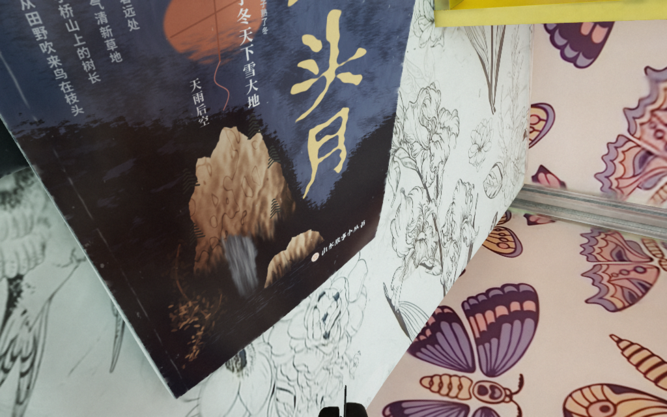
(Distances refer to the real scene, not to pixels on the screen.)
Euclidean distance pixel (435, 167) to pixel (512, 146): 219 mm
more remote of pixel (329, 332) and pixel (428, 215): Pixel (428, 215)
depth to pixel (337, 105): 193 mm
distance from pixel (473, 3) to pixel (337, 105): 213 mm
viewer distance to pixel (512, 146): 574 mm
